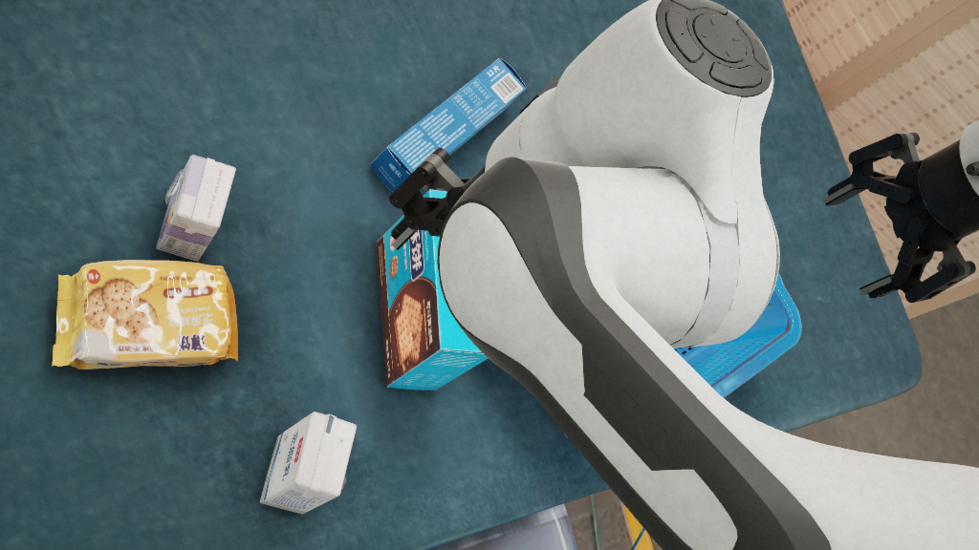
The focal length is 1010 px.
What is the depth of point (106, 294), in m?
0.864
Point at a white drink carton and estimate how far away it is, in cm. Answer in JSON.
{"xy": [319, 478], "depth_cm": 83.8}
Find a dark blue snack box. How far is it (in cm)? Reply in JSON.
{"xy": [422, 139], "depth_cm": 107.9}
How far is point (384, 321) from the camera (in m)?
1.029
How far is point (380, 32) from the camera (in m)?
1.167
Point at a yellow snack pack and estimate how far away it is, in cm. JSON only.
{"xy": [119, 292], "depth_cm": 86.9}
